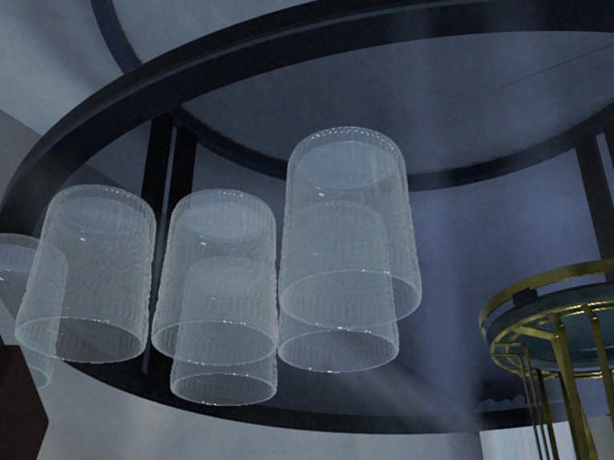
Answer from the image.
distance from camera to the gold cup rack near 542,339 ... 661 mm.
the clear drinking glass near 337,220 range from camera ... 369 mm.
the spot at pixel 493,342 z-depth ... 610 mm.
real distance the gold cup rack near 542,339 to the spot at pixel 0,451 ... 627 mm.
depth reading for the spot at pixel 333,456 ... 1574 mm.
